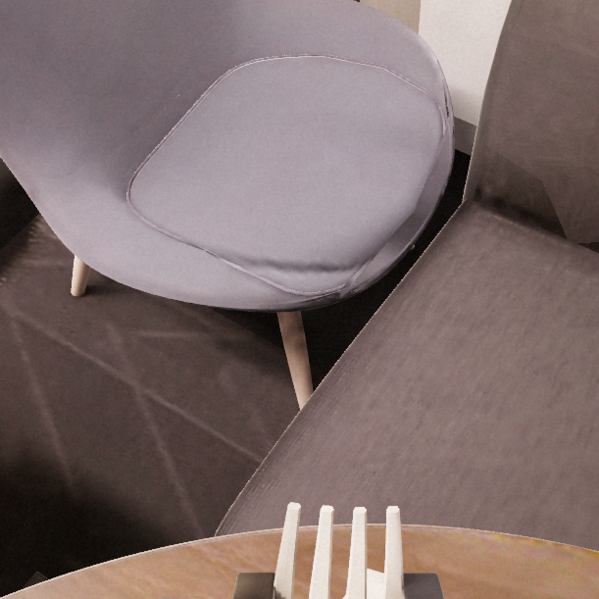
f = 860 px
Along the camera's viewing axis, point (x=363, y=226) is 1.33 m out.
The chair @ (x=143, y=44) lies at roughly 1.50 m from the camera.
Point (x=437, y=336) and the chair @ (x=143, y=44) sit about 0.74 m from each other.
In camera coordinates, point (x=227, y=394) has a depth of 1.61 m.
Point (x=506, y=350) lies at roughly 1.16 m from the camera.
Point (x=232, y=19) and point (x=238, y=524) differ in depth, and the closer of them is point (x=238, y=524).
